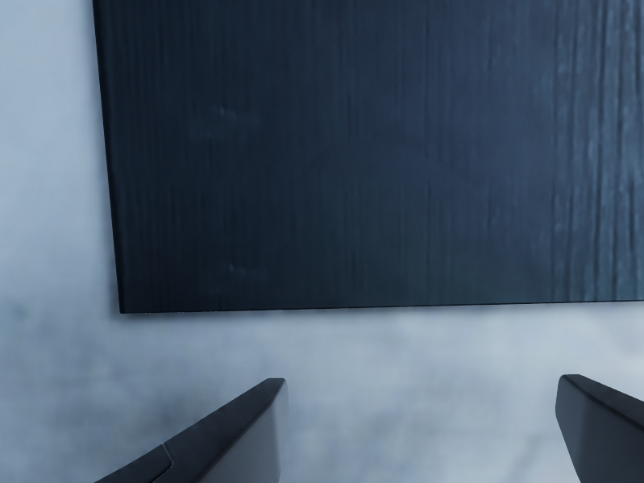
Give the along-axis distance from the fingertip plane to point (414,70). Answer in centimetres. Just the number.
3.4
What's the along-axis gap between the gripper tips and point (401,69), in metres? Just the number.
0.034
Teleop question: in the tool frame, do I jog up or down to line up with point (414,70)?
up
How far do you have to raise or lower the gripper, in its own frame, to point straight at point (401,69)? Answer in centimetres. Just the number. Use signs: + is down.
-7.0
